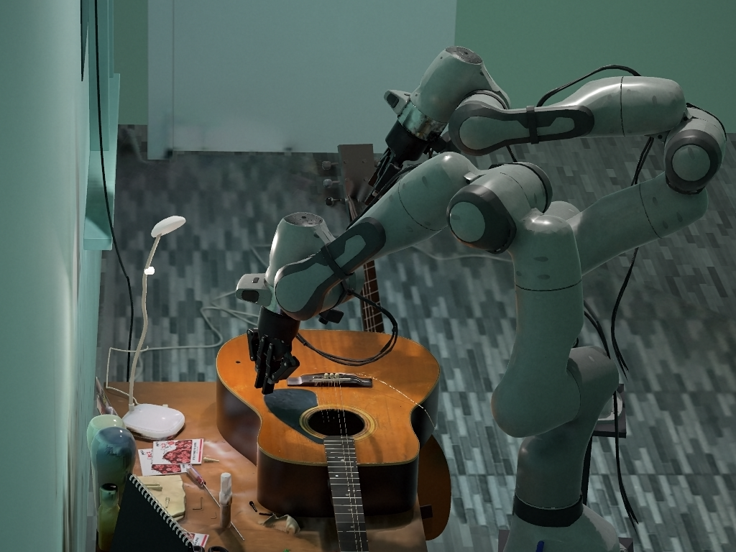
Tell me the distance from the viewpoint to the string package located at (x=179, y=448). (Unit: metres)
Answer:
4.49
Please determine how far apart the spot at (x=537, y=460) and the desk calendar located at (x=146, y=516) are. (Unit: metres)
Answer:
0.66
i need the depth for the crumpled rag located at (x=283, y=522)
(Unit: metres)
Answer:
4.25
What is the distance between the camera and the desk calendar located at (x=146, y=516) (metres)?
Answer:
3.99
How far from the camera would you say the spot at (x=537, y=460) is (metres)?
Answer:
4.05
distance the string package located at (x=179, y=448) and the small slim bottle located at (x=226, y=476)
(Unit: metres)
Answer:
0.30
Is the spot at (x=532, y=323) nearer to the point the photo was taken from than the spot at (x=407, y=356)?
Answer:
yep
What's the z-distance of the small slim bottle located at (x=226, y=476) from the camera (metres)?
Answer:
4.21
